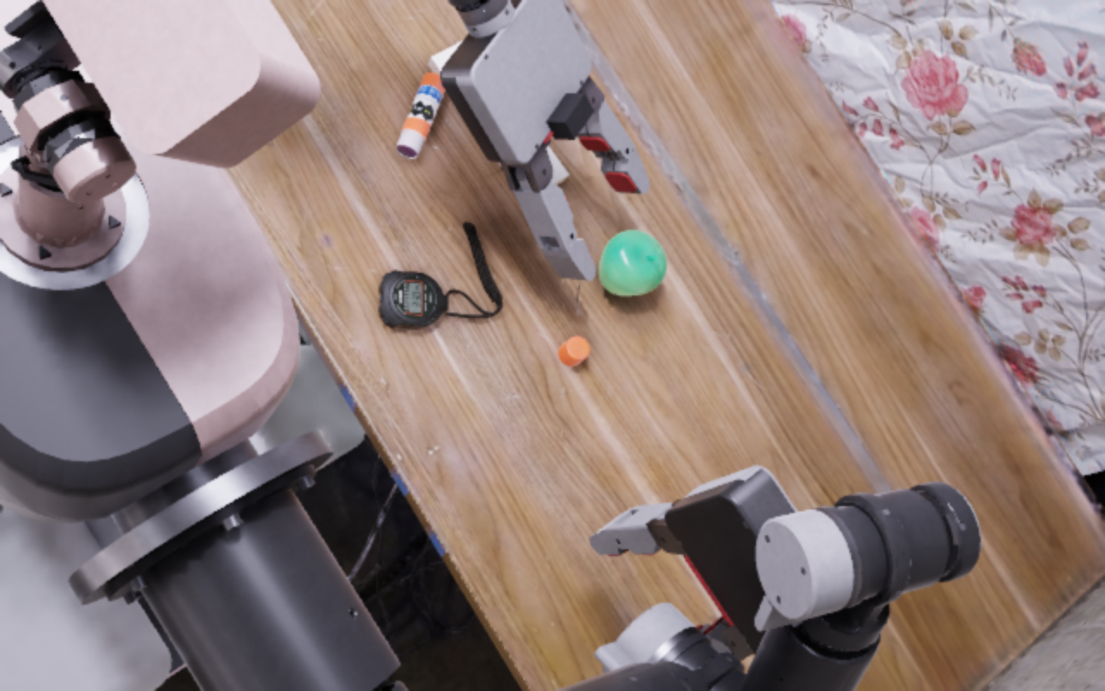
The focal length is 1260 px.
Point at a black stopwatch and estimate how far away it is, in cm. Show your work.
Pixel: (427, 303)
Endpoints: (379, 299), (448, 299)
Span in the image = 448 - 379 = 69 px
True span ≈ 7.2 cm
Depth = focal length × true span / span in the image = 1260 × 7.2 / 69 = 131.5 cm
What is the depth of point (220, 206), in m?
0.704
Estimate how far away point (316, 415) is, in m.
1.942
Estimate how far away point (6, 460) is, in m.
0.638
